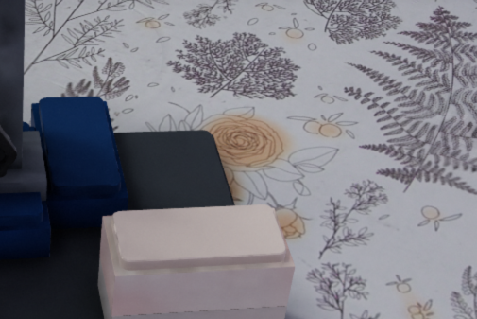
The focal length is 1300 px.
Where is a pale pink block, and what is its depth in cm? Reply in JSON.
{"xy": [202, 244], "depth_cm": 45.2}
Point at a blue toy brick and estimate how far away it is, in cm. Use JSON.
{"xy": [24, 217], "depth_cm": 48.4}
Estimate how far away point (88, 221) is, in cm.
50.9
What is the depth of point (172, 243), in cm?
45.1
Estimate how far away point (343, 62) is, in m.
0.645
